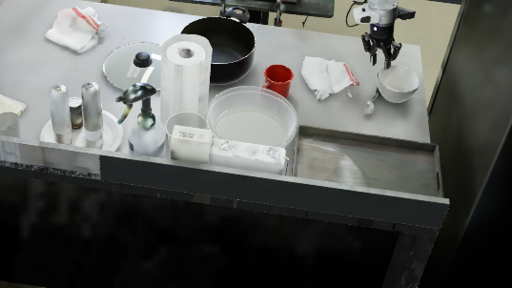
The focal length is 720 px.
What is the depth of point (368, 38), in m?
2.263
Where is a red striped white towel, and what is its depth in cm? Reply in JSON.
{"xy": [339, 76], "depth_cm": 231.8}
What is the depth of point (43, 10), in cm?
251.2
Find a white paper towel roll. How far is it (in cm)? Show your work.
Location: (189, 72)
Opposite edges: (185, 111), (187, 34)
Apparent size = sqrt((187 - 185)**2 + (111 - 34)**2) = 77 px
True size ~ 21.4 cm
Distance from the camera = focal length * true size / apparent size = 720 * 21.4 / 77 = 200.1 cm
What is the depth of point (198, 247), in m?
2.327
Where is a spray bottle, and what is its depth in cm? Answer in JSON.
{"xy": [144, 128], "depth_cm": 188.0}
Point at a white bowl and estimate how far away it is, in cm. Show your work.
Location: (394, 83)
Opposite edges: (377, 83), (419, 83)
Apparent size = 419 - 377 = 42 px
True size ~ 13.3 cm
Distance from the camera = focal length * true size / apparent size = 720 * 13.3 / 42 = 228.0 cm
